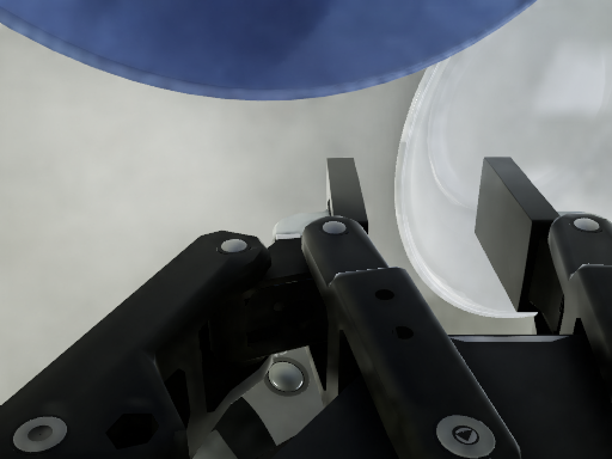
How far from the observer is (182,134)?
0.632ft

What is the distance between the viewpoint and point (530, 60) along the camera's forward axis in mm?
221

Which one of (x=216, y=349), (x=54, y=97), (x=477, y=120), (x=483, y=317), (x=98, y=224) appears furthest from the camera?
(x=483, y=317)

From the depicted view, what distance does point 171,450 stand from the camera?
74mm

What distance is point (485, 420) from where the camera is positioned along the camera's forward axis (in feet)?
0.23

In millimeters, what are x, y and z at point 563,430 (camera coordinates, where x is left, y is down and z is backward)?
(-31, 24, -78)

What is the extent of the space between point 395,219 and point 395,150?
0.091 ft

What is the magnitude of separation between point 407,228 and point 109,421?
0.433 ft

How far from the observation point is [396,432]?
0.241 ft

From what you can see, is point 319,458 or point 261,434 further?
point 261,434

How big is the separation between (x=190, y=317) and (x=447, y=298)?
136 millimetres

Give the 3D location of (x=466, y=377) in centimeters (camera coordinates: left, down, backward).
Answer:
(-1.9, 1.7, -7.7)

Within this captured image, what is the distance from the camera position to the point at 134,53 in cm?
11.8

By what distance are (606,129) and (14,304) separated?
0.22 m

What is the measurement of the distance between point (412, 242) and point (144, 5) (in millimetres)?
105

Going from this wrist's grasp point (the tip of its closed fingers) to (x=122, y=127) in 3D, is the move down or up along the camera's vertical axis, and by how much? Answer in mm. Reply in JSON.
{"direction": "up", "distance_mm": 20}

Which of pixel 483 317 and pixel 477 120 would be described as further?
pixel 483 317

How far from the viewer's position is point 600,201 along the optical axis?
0.25 m

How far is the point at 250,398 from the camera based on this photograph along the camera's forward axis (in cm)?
21.4

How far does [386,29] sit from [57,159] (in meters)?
0.10

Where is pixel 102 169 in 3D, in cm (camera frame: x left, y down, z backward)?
(5.9, -1.7, -18.9)

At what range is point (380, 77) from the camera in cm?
12.9

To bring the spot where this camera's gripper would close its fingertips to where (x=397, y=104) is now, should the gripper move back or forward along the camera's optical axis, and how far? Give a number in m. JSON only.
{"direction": "forward", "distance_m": 0.047}

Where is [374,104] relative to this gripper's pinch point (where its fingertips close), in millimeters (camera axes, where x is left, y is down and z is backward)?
(6, -31, -44)

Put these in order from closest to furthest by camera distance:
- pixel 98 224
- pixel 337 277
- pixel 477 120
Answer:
pixel 337 277 → pixel 98 224 → pixel 477 120

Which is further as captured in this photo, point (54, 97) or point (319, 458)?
point (54, 97)

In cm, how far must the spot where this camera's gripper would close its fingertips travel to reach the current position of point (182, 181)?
7.3
